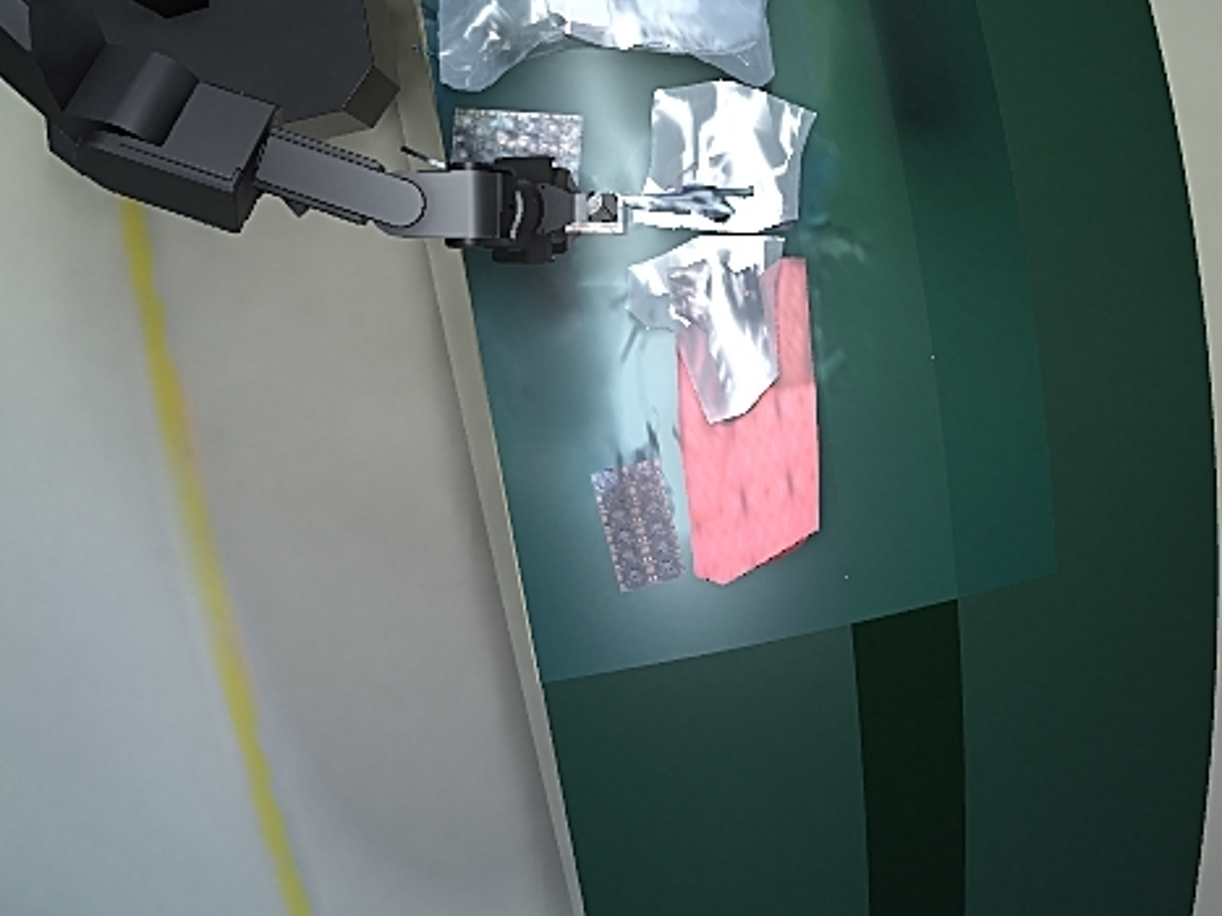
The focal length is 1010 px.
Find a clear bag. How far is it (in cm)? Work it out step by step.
Location: (728, 134)
Endpoints: (651, 146), (800, 171)
Apparent span = √((800 − 651)² + (171 − 146)²) = 151 px
Real span ≈ 15.6 cm
Depth = focal length × real span ÷ apparent span = 1010 × 15.6 ÷ 151 = 104.3 cm
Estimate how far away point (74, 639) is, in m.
1.960
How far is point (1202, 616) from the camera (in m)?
0.996
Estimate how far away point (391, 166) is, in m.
1.806
